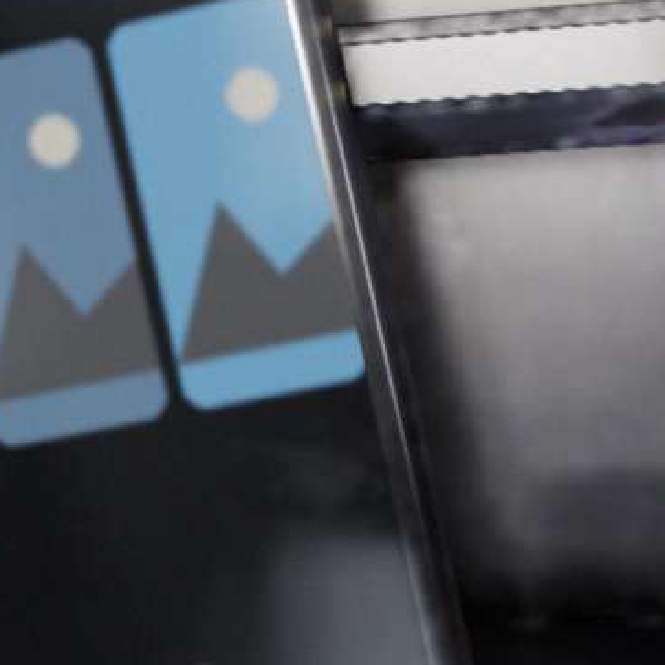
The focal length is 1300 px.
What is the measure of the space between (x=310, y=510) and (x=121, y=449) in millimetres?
17

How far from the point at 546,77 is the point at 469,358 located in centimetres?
3.5

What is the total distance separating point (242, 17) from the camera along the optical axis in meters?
0.11

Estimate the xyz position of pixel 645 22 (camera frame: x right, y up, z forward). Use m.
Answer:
(0.027, 0.026, 0.108)

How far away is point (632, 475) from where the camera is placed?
0.13 meters

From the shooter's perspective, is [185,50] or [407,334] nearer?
[185,50]

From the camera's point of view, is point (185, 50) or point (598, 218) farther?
point (598, 218)

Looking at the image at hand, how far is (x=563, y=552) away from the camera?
0.14 meters

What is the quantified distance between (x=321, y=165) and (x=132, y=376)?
0.02m

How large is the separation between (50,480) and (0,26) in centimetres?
3.9

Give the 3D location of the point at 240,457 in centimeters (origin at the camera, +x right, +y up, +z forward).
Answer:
(-0.8, -1.0, 11.1)

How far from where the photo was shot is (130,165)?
0.11 metres

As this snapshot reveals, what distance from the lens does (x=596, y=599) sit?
135 mm

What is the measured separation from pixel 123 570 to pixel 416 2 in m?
0.06

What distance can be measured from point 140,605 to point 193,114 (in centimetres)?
4.2

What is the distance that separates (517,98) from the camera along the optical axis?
111mm

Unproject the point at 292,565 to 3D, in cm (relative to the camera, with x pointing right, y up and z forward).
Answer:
(-0.3, -2.0, 11.1)

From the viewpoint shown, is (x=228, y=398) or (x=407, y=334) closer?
(x=228, y=398)

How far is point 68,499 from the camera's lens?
11.4 centimetres

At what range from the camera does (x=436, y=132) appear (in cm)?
12.3

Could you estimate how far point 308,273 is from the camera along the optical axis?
4.26 inches
